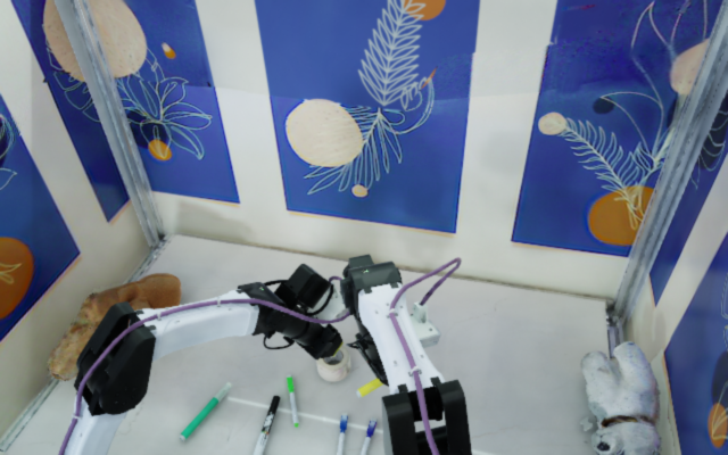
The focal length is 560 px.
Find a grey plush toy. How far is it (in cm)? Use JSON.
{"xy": [631, 393], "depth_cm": 98.2}
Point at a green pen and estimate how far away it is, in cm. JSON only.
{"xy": [182, 436], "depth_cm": 106.3}
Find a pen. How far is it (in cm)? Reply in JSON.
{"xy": [259, 449], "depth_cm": 103.4}
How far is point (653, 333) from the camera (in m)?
1.11
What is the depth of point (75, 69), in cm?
119.9
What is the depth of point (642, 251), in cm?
117.7
